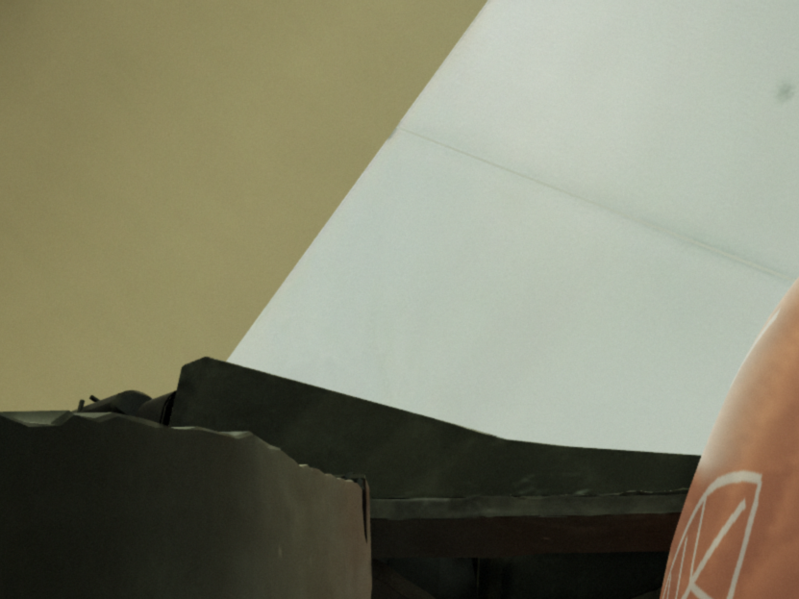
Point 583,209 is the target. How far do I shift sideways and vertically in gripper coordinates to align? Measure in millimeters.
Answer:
The alignment correction needed for point 583,209 in gripper coordinates is 2 millimeters to the right and 20 millimeters down.
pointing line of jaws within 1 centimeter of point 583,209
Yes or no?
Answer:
no
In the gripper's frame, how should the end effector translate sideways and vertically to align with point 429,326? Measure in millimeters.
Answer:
It's 52 millimeters to the left and 63 millimeters down in the gripper's frame.
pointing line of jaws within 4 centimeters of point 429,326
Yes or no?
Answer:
no
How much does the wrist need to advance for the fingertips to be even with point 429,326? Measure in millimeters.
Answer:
351 millimeters or so.
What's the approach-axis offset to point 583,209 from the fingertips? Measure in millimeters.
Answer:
341 millimeters more.
